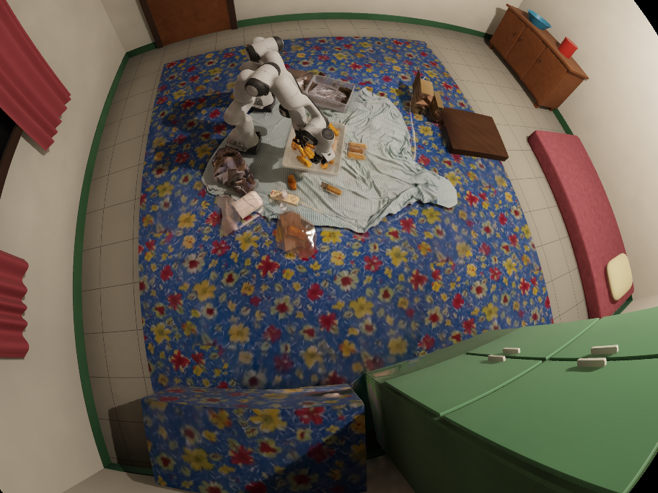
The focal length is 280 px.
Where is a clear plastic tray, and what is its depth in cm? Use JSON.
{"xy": [293, 162], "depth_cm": 176.9}
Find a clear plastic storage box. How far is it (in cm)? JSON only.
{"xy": [324, 79], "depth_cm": 192.8}
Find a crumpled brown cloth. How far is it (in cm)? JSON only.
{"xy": [224, 170], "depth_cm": 162.3}
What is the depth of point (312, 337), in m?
1.46
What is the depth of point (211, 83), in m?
2.00
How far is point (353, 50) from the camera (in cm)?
221.3
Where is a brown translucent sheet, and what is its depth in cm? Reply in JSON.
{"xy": [299, 236], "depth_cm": 159.0}
